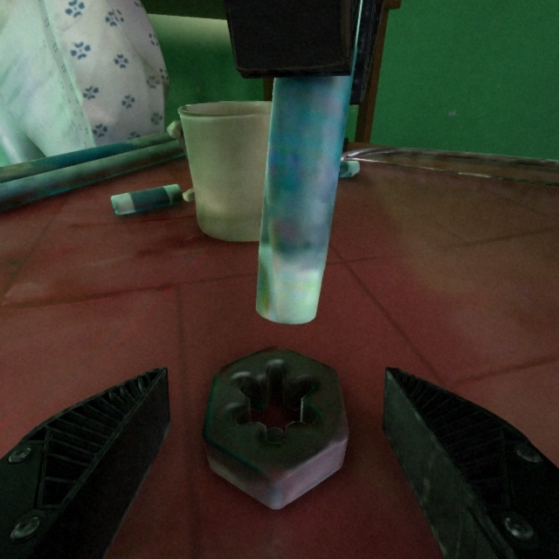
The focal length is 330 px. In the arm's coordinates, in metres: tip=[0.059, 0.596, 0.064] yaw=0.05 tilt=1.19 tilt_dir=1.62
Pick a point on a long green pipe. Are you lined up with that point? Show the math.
Long green pipe: pixel (55, 182)
Going straight down, the gripper lands at: (277, 406)
Error right in the image ≈ -0.259 m
Error up in the image ≈ 0.284 m
Image right, in the arm's axes = (cos(yaw), sin(yaw)) = (cos(0.05), sin(0.05)) = (0.999, 0.050)
Image up, in the arm's axes = (-sin(yaw), cos(yaw)) = (-0.050, 0.999)
Move = error right × image right + error up × image up = -0.259 × (0.999, 0.050) + 0.284 × (-0.050, 0.999) = (-0.273, 0.271) m
Goal = tip + move = (0.059, 0.596) + (-0.273, 0.271) = (-0.214, 0.867) m
Distance to move = √((-0.273)² + 0.271²) = 0.385 m
Lined up (within 0.02 m)? 0.385 ≥ 0.02, so no
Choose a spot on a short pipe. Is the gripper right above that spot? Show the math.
Short pipe: pixel (175, 193)
Going straight down, the gripper lands at: (277, 406)
Error right in the image ≈ -0.112 m
Error up in the image ≈ 0.253 m
Image right, in the arm's axes = (cos(yaw), sin(yaw)) = (cos(0.05), sin(0.05)) = (0.999, 0.050)
Image up, in the arm's axes = (-sin(yaw), cos(yaw)) = (-0.050, 0.999)
Move = error right × image right + error up × image up = -0.112 × (0.999, 0.050) + 0.253 × (-0.050, 0.999) = (-0.125, 0.247) m
Goal = tip + move = (0.059, 0.596) + (-0.125, 0.247) = (-0.066, 0.843) m
Distance to move = √((-0.125)² + 0.247²) = 0.277 m
Lined up (within 0.02 m)? 0.277 ≥ 0.02, so no
